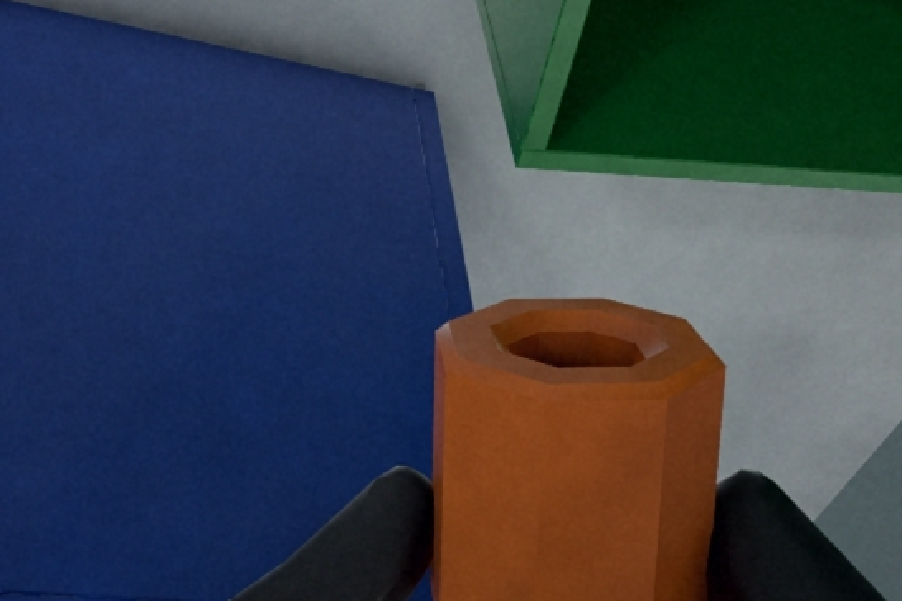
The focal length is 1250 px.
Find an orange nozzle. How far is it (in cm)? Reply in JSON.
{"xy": [526, 511], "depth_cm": 9.6}
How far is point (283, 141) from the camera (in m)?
0.235
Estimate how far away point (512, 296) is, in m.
0.317
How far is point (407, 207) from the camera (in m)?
0.234
